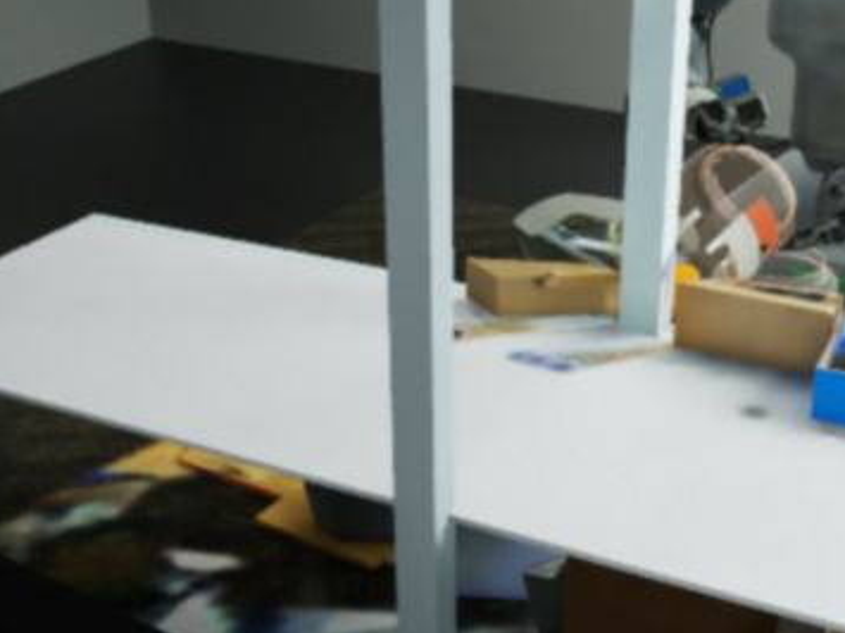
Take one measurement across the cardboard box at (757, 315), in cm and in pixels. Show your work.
Actual span ≈ 9.1 cm
Opposite edges: (750, 361), (762, 283)
Span in the image = √((762 − 750)² + (361 − 283)²) = 79 px
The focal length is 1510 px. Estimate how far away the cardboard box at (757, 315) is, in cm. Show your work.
Depth = focal length × actual span ÷ span in the image = 1510 × 9.1 ÷ 79 = 173.9 cm
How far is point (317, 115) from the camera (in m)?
3.976
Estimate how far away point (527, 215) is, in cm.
296.9
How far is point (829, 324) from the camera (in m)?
1.649
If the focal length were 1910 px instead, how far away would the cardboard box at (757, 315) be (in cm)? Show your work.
Depth = focal length × actual span ÷ span in the image = 1910 × 9.1 ÷ 79 = 220.0 cm
